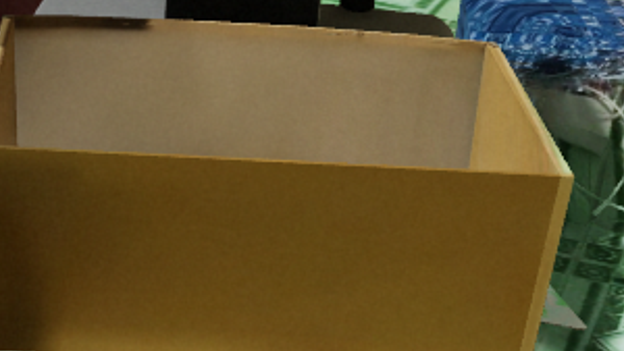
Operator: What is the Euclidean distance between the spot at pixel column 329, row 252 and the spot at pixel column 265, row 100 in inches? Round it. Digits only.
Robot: 8
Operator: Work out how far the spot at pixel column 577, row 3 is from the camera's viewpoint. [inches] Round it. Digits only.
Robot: 75
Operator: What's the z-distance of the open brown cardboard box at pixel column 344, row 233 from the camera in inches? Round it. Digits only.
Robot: 32
